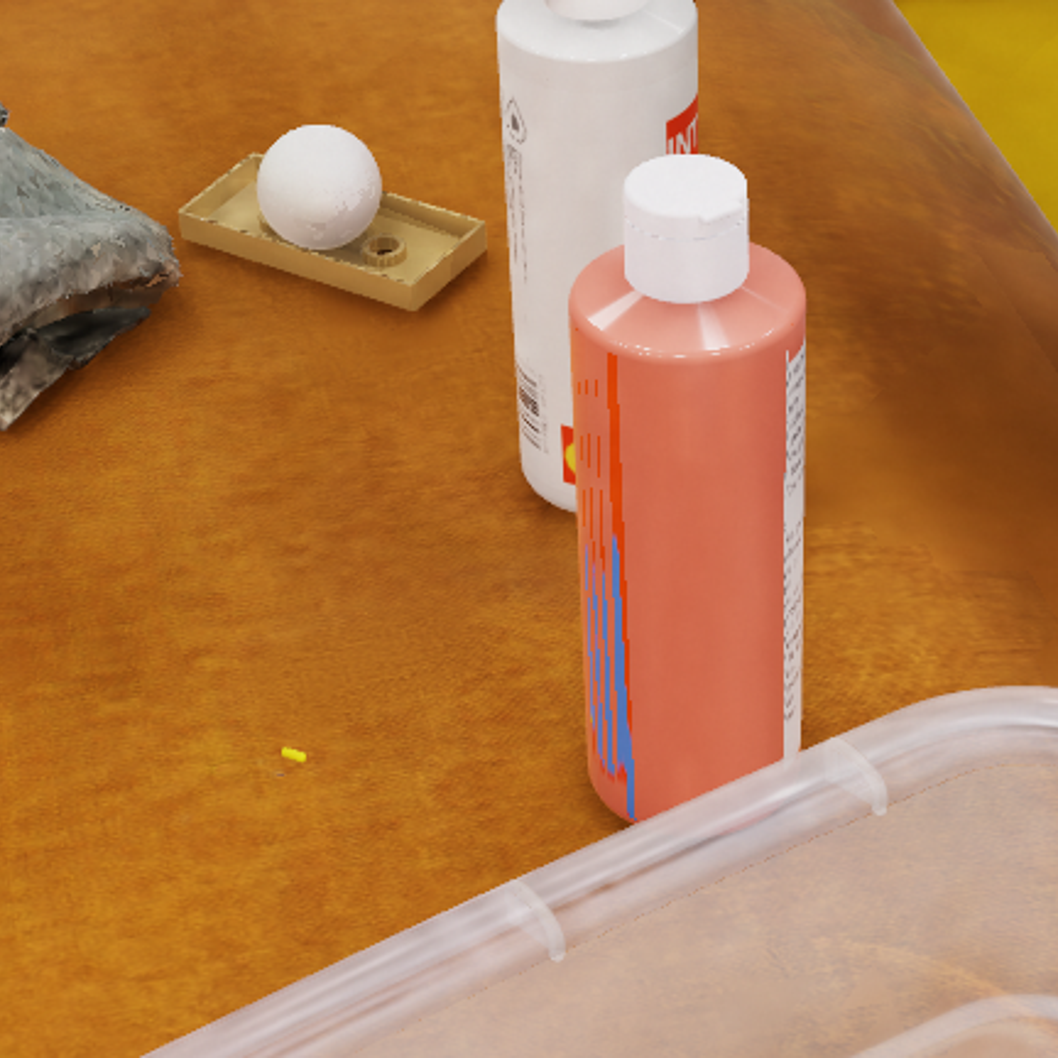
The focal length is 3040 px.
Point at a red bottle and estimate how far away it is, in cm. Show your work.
Location: (667, 520)
Edges: (578, 536), (802, 531)
Size in pixels = √((802 - 578)² + (536 - 531)²) = 224 px
Physical size ≈ 5.0 cm
Distance = focal length × physical size / size in pixels = 3040 × 5.0 / 224 = 67.9 cm
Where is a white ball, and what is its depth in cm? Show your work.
Location: (297, 192)
Edges: (274, 142), (362, 229)
Size in pixels = √((362 - 274)² + (229 - 142)²) = 124 px
Physical size ≈ 3.7 cm
Distance = focal length × physical size / size in pixels = 3040 × 3.7 / 124 = 90.7 cm
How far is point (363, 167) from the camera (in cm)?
90.7
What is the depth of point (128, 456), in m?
0.85
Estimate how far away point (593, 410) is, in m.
0.65
